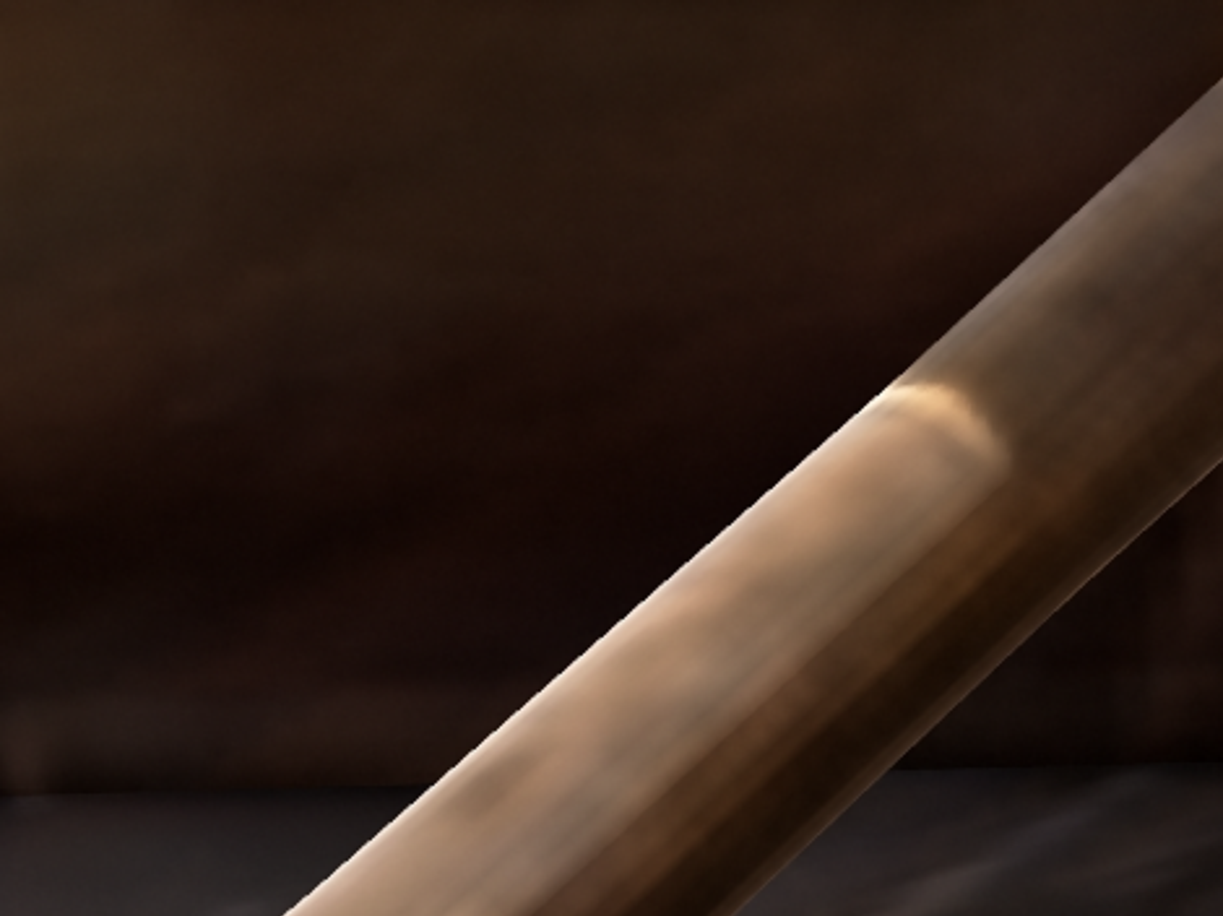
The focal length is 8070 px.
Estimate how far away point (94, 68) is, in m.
0.668
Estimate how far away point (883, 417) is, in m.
0.615
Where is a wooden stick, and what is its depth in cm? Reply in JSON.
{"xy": [558, 862], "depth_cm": 58.6}
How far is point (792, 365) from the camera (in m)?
0.682
